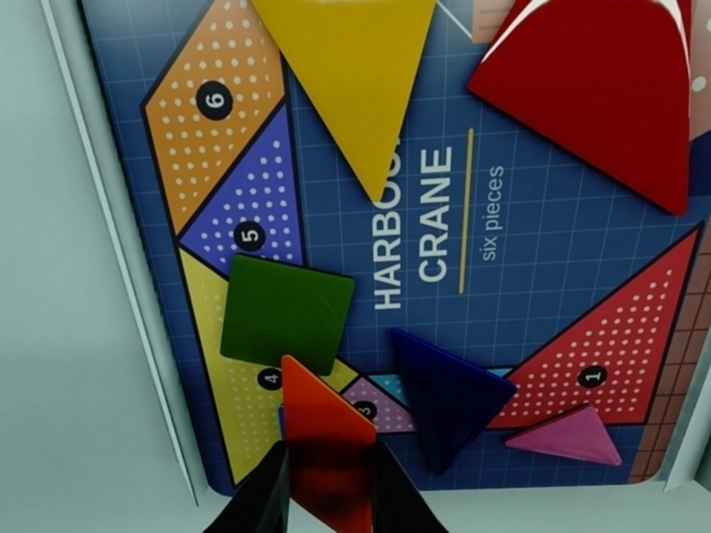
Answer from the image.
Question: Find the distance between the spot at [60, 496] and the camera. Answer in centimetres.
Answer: Its depth is about 16.3 centimetres.

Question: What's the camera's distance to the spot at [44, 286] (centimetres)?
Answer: Roughly 12.9 centimetres.

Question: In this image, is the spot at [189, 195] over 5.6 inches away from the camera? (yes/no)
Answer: no

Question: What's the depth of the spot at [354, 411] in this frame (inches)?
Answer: Looks like 3.7 inches.

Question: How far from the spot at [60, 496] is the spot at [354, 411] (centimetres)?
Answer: ~14.9 centimetres

